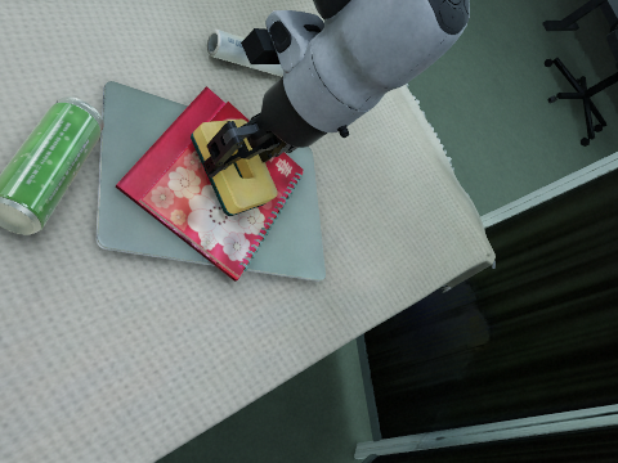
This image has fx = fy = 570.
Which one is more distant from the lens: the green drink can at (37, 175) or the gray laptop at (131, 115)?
The gray laptop

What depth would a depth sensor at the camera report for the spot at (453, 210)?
106 centimeters

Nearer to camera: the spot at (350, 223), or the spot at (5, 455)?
The spot at (5, 455)

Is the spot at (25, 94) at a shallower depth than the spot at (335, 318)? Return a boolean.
True

